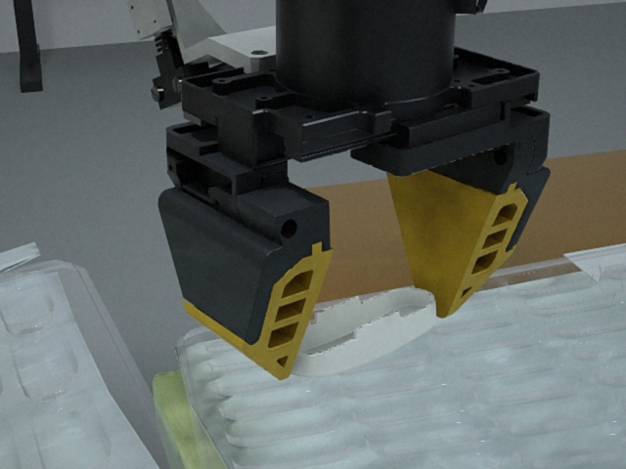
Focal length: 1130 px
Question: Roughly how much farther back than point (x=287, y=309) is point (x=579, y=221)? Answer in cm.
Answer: 72.9 cm

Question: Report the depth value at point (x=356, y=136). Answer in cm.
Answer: 33.6 cm

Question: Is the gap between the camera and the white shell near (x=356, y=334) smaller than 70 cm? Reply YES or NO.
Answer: YES

